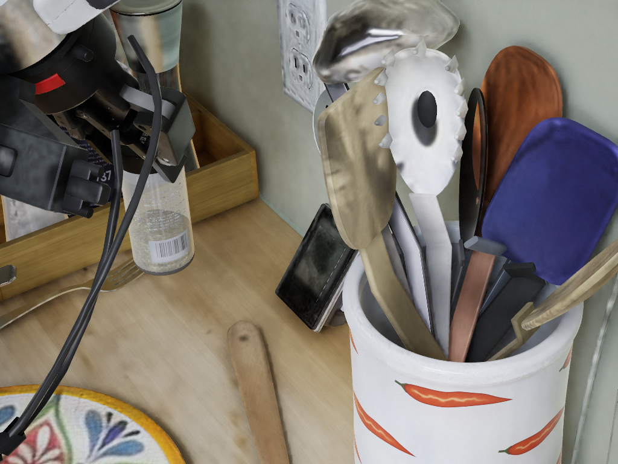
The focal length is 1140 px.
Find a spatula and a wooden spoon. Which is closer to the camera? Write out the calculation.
Spatula: at (371, 180), depth ≈ 67.2 cm
Wooden spoon: at (258, 375), depth ≈ 87.4 cm
Depths: 67.2 < 87.4
Closer: spatula
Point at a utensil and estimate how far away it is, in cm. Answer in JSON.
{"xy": [432, 120], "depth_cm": 67.3}
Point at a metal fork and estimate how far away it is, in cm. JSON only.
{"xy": [12, 317], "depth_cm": 94.5}
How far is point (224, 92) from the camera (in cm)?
108.2
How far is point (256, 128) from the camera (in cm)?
104.7
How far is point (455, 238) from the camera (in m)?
0.738
